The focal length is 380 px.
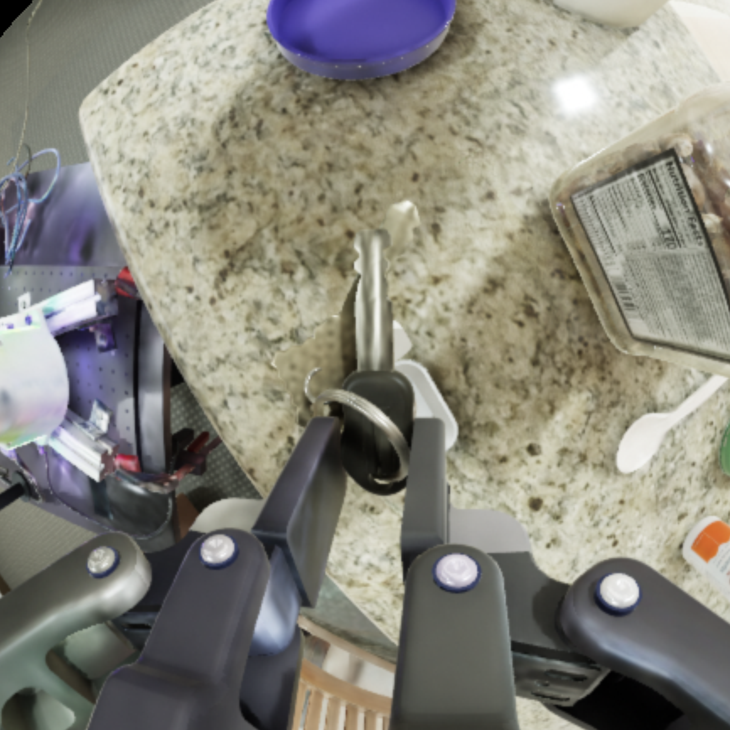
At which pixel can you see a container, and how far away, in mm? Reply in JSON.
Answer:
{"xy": [687, 253], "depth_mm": 101}

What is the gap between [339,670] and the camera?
1.015 metres

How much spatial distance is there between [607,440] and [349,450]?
21.4cm

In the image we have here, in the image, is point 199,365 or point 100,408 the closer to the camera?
point 199,365

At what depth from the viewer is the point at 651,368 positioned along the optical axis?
0.679 feet

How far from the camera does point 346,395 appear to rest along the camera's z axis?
0.253 ft

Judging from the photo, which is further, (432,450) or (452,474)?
(452,474)

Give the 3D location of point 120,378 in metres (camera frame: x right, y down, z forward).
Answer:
(-0.341, 0.013, 0.458)

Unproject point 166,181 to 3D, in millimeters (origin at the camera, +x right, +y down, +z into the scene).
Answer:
(-132, -117, 206)

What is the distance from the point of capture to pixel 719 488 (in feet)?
0.715

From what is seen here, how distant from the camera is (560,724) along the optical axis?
0.279 m

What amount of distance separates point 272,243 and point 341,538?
190mm

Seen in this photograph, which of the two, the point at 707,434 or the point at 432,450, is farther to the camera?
the point at 707,434

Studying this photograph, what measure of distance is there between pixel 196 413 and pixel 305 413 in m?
1.322

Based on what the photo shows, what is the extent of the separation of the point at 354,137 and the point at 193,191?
103 mm

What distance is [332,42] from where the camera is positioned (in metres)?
0.184

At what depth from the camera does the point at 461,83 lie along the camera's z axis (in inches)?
7.34

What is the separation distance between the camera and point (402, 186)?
200 millimetres
